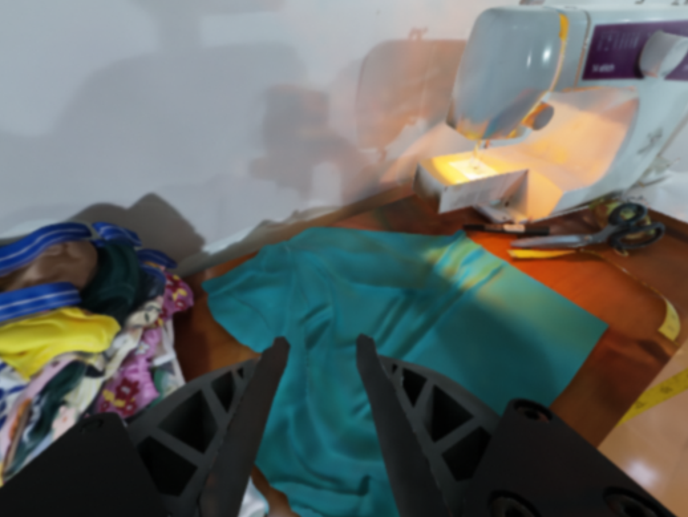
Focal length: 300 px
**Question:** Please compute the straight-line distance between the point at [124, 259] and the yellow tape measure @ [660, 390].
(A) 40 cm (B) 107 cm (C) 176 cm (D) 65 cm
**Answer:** D

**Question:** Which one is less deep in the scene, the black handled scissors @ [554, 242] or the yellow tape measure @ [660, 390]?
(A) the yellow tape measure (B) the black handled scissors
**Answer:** A

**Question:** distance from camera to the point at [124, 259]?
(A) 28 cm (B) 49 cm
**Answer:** A

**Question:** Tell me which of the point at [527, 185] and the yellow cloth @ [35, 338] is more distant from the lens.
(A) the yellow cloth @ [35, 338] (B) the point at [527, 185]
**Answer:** B

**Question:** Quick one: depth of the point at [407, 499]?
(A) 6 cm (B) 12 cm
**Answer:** A

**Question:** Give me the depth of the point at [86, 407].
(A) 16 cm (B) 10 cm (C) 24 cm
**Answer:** C

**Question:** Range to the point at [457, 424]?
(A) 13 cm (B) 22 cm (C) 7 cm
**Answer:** C

